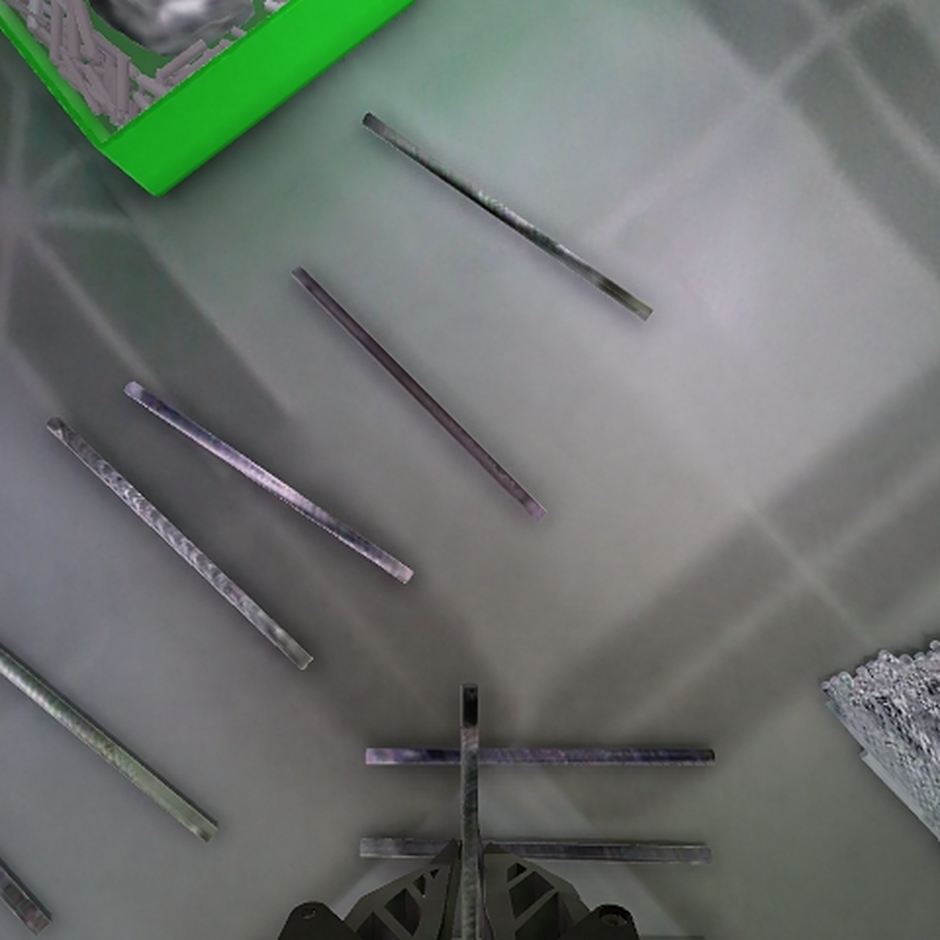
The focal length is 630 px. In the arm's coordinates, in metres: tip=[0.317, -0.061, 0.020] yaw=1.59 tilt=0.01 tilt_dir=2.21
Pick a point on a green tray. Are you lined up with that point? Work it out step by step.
Green tray: at (249, 79)
Where the gripper would land: (471, 795)
Error right in the picture ≈ -0.070 m
Error up in the picture ≈ 0.227 m
Picture right, in the arm's axes = (cos(yaw), sin(yaw)) = (cos(1.59), sin(1.59)) = (-0.019, 1.000)
Picture up, in the arm's axes = (-sin(yaw), cos(yaw)) = (-1.000, -0.019)
Move = error right * picture right + error up * picture up = -0.070 * (-0.019, 1.000) + 0.227 * (-1.000, -0.019) = (-0.226, -0.074) m
Goal = tip + move = (0.317, -0.061) + (-0.226, -0.074) = (0.091, -0.135) m
Distance to move = sqrt((-0.226)^2 + (-0.074)^2) = 0.238 m
Lined up (within 0.02 m)? 0.238 >= 0.02, so no
